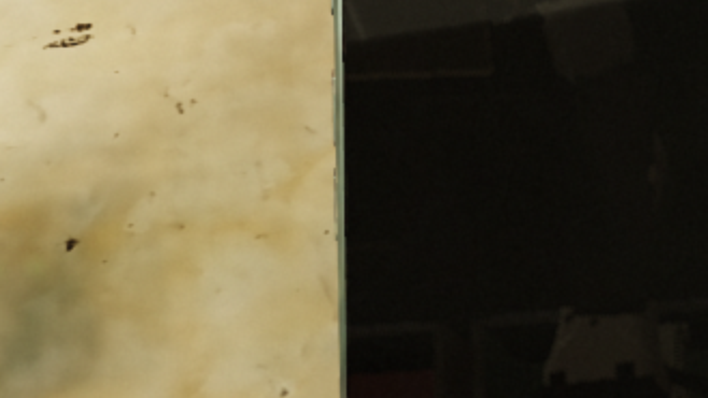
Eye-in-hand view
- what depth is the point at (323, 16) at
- It's about 336 mm away.
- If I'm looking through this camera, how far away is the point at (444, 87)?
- Close to 129 mm.
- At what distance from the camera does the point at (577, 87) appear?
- About 128 mm from the camera.
